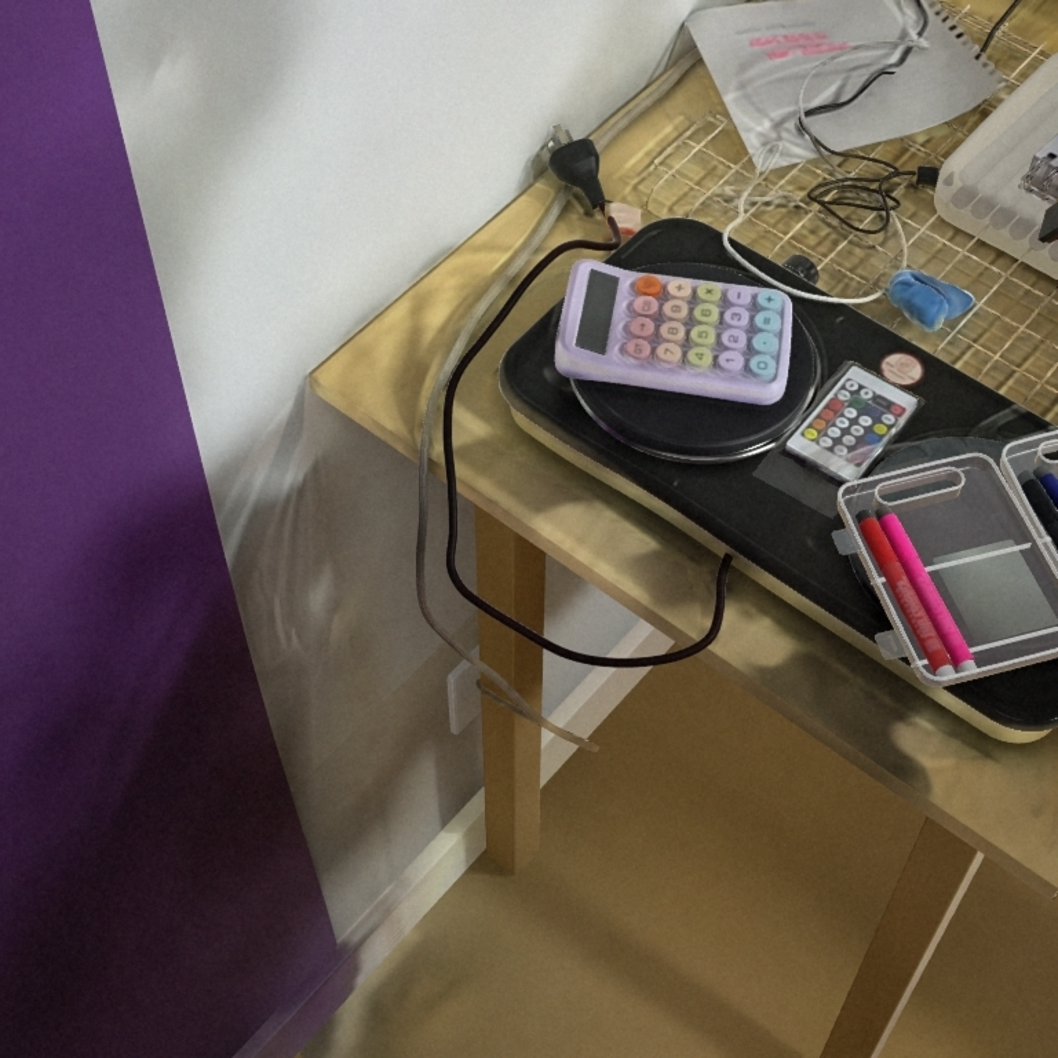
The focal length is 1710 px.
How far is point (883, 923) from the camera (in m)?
1.45
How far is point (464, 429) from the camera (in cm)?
114.4
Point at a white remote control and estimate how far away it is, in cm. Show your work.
Position in the image: (861, 419)
Edge pixels: (806, 411), (874, 466)
Size in the image = √((874 - 806)² + (466 - 411)²) = 87 px
Real size ≈ 5.7 cm
Distance = focal length · real size / size in the image = 1710 · 5.7 / 87 = 112.0 cm
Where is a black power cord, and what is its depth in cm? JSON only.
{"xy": [449, 559], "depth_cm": 108.7}
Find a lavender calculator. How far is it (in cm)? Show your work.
Position in the image: (715, 349)
Edge pixels: (560, 315), (790, 348)
Size in the image = √((790 - 560)² + (348 - 315)²) = 232 px
Real size ≈ 14.7 cm
Distance = focal length · real size / size in the image = 1710 · 14.7 / 232 = 108.3 cm
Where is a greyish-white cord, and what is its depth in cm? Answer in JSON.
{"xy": [559, 201], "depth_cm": 125.9}
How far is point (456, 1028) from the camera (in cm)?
190.4
